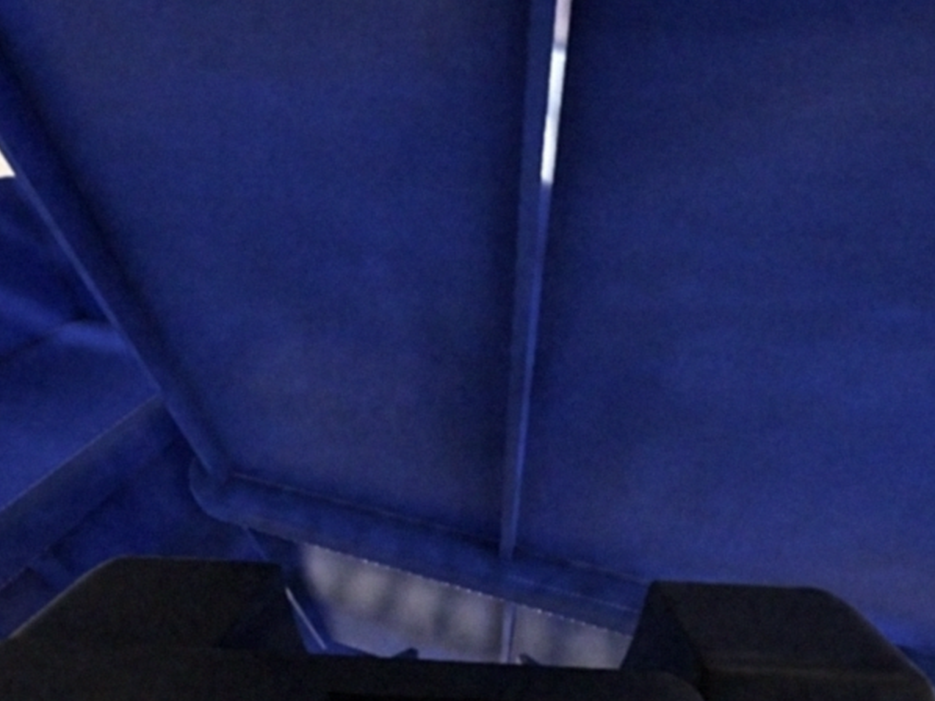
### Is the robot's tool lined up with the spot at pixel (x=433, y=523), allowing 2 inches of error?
Yep.

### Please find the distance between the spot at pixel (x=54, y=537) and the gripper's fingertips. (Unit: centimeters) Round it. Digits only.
14

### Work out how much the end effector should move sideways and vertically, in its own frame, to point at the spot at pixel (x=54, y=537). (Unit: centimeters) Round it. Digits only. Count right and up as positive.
(-13, 4)

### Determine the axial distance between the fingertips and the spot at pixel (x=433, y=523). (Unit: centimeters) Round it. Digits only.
2

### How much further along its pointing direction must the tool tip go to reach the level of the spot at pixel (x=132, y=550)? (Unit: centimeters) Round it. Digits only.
4

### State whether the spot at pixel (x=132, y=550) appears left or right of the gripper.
left

